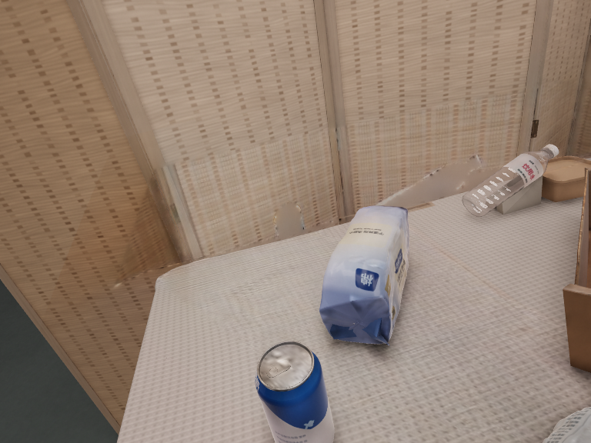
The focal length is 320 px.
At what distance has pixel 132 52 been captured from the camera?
0.63 m

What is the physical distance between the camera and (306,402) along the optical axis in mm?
281

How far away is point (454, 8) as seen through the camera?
0.81 metres

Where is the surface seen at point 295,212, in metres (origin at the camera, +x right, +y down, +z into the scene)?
(0.001, -0.026, 0.968)

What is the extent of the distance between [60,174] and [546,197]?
1055 mm

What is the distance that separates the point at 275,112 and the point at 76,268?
0.64 metres

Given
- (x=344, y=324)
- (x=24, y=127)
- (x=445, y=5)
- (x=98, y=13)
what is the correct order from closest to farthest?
(x=344, y=324), (x=98, y=13), (x=24, y=127), (x=445, y=5)

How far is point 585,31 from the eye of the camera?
3.323 ft

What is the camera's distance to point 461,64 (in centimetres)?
85.9

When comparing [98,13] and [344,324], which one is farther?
[98,13]

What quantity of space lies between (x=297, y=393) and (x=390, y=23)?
0.91 metres

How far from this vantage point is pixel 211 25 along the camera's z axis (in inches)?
27.48

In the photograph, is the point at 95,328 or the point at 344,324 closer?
the point at 344,324

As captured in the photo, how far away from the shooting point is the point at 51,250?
794 millimetres

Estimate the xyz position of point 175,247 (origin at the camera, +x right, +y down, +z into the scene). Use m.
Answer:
(-0.294, 0.063, 0.789)

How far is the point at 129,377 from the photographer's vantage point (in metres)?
1.00

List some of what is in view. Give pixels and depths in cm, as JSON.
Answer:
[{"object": "clear plastic bottle", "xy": [485, 202], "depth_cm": 64.5}, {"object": "grey block", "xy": [527, 199], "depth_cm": 67.2}]

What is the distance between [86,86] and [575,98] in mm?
1465
